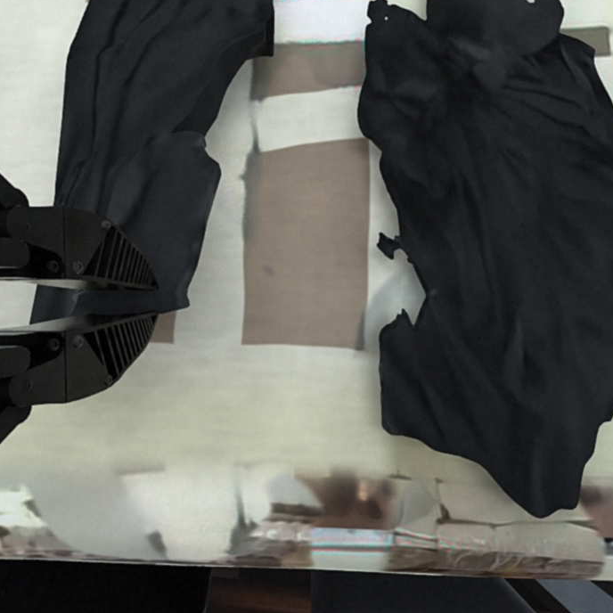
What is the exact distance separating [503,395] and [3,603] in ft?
1.82

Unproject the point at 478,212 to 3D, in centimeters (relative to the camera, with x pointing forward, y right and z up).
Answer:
(25.9, 11.2, 6.1)

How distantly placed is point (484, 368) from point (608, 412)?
74 mm

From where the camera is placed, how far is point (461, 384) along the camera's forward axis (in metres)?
0.24

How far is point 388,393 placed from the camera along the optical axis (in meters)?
0.24

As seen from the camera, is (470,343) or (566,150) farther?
(566,150)

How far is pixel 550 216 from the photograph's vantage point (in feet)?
0.84

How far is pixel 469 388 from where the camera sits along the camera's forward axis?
24.0cm

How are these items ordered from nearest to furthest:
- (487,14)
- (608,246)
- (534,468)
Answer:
(534,468) < (608,246) < (487,14)

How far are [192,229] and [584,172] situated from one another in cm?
25.4

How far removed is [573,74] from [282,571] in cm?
84.2

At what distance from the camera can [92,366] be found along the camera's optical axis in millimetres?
129

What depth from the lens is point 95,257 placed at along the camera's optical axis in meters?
0.13

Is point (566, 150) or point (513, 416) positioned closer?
point (513, 416)

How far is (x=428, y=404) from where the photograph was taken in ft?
0.78

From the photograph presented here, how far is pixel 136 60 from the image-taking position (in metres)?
0.24

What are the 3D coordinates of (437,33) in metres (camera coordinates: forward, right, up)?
(0.282, 0.094, 0.196)
